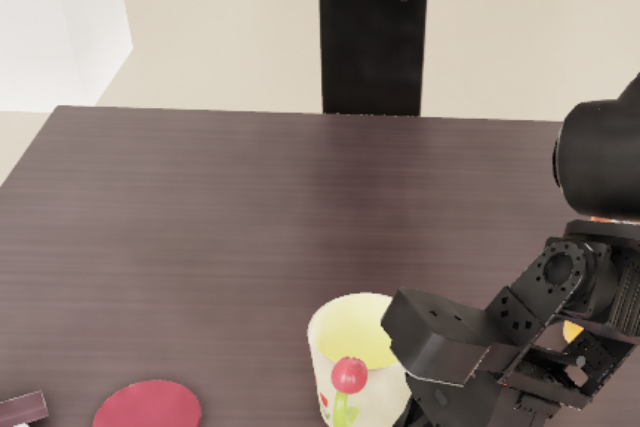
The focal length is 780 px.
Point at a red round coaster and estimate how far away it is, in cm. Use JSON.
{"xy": [162, 408], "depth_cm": 68.0}
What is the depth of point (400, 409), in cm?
65.6
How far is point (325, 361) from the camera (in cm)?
60.7
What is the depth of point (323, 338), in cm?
66.5
